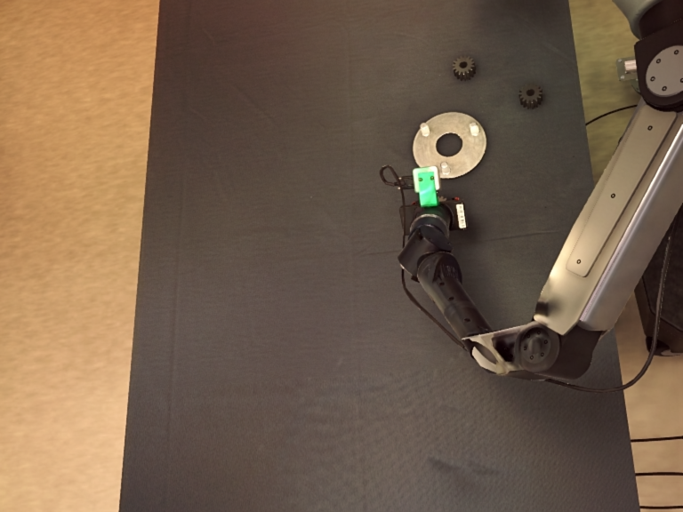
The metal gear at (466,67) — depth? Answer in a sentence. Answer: The estimated depth of the metal gear at (466,67) from the camera is 1.48 m.
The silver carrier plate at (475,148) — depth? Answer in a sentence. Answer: The estimated depth of the silver carrier plate at (475,148) from the camera is 1.44 m.
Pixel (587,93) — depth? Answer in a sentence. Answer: The estimated depth of pixel (587,93) from the camera is 2.40 m.
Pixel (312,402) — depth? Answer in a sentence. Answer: The estimated depth of pixel (312,402) from the camera is 1.37 m.
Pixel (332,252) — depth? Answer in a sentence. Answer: The estimated depth of pixel (332,252) from the camera is 1.46 m.
